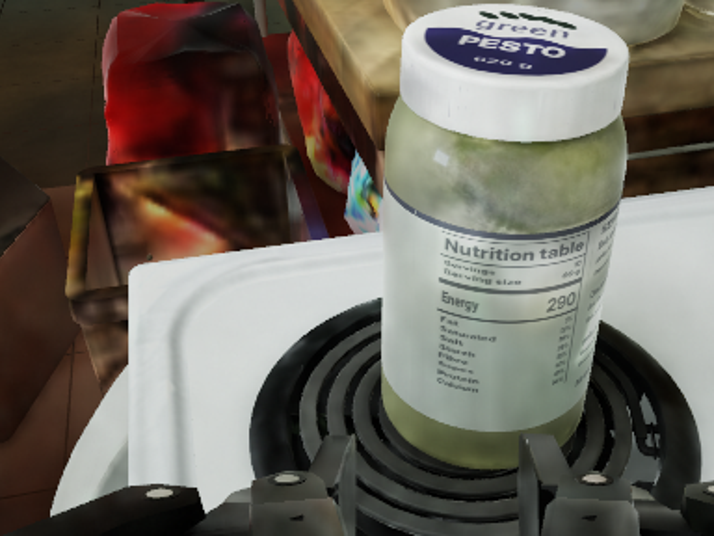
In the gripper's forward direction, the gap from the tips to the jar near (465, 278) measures 12 cm.
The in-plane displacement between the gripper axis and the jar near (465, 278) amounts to 1 cm to the right and 3 cm up.
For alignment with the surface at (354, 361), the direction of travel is left.
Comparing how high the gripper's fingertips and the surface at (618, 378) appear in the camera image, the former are lower.
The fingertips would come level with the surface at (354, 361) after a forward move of 22 cm.
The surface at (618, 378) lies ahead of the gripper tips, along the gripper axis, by 22 cm.
